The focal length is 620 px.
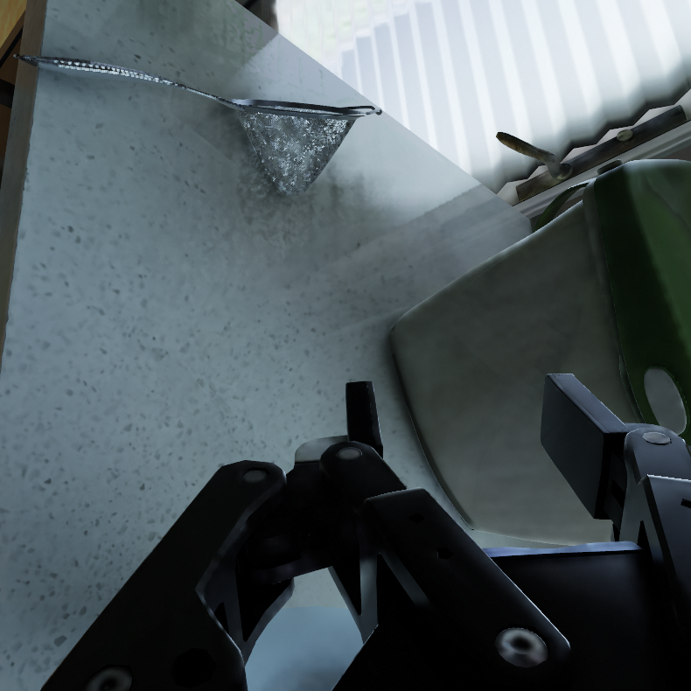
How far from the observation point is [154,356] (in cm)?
35.0

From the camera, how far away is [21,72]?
0.374 m

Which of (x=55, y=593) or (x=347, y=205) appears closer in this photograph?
(x=55, y=593)

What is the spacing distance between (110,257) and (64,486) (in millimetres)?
127

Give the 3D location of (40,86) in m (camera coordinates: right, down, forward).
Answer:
(-0.167, -0.143, 0.349)

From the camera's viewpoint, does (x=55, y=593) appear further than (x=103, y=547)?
No

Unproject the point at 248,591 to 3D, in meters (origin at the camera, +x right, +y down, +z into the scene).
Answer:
(-0.019, 0.047, 0.120)

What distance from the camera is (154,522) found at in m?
0.321

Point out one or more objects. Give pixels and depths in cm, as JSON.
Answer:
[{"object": "silver strainer", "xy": [45, 63], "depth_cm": 33.9}]

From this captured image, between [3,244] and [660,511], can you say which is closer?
[660,511]

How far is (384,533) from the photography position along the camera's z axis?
0.093 meters

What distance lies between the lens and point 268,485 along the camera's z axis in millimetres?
114

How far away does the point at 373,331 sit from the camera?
1.664 ft

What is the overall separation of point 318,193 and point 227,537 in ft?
1.428

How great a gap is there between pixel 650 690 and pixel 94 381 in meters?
0.297

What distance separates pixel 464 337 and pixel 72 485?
282 mm

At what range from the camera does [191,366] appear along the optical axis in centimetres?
36.6

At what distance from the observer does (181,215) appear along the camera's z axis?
39.5 cm
